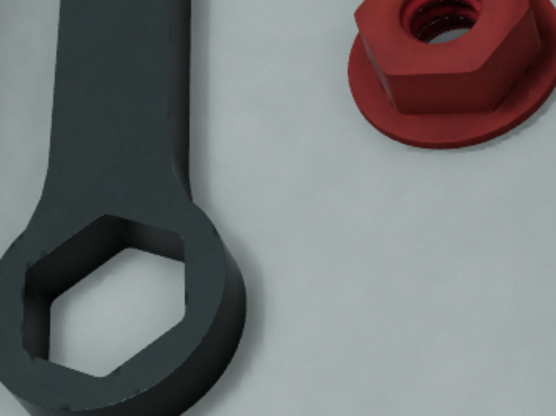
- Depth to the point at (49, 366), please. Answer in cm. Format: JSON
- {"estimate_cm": 26.2}
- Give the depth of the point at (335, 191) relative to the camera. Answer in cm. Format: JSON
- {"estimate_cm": 27.7}
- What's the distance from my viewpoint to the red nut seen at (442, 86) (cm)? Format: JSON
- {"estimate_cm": 27.0}
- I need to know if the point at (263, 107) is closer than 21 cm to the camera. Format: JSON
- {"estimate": false}
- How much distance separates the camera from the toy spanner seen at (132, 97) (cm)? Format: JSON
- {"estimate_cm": 28.6}
